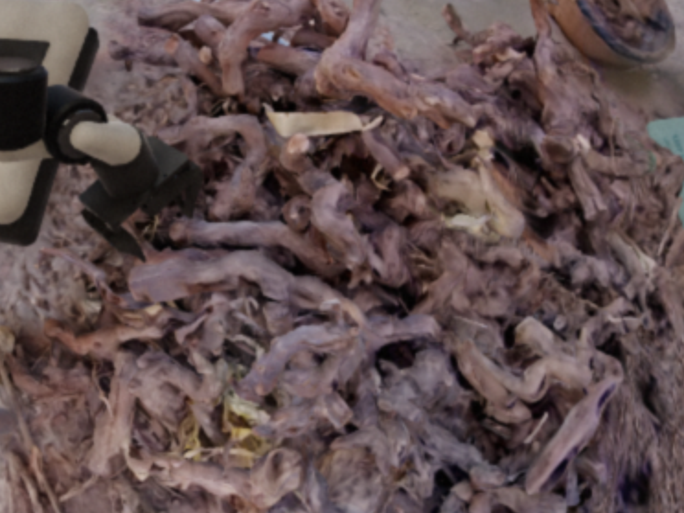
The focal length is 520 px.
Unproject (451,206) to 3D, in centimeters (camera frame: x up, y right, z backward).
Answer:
(7.8, 17.7, -82.1)

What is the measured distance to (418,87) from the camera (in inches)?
26.13

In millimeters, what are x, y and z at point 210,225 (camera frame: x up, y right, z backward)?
(47, -198, -760)

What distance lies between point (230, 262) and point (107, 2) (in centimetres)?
81.1

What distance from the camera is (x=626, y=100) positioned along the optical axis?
57.09 inches

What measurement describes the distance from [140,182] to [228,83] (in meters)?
0.366

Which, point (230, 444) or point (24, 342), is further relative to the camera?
point (24, 342)

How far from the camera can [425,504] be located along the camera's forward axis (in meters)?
0.748

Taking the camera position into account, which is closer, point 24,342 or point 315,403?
point 315,403

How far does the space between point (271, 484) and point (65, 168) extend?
0.699m

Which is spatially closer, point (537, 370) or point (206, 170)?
point (537, 370)

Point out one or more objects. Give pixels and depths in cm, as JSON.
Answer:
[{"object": "big knobbed root", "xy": [326, 78], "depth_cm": 68.9}]

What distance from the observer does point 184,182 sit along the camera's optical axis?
19.04 inches

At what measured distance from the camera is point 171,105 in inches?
35.44

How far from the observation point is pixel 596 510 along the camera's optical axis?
0.762 meters

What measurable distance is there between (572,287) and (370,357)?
474 millimetres

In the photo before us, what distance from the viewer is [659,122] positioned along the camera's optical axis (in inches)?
55.50

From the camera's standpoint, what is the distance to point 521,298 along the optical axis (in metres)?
0.866
